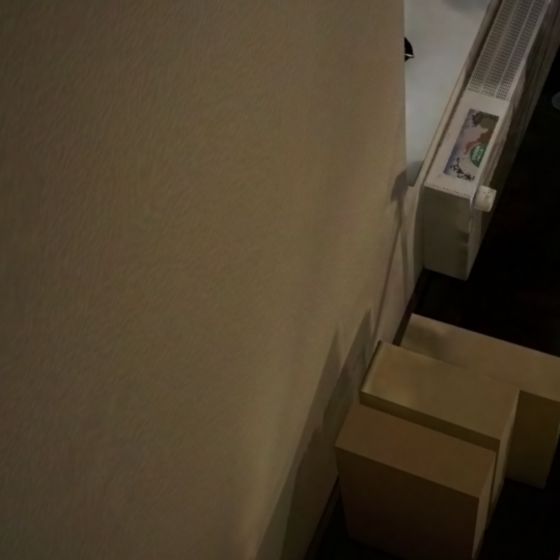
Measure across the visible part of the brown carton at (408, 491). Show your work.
Physical size: about 38.1 cm
Opposite edges: (337, 466), (486, 519)
Apparent size = sqrt((486 - 337)^2 + (519 - 466)^2) = 158 px
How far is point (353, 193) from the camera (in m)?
2.834
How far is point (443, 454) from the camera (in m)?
3.104
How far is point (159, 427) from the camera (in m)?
2.101
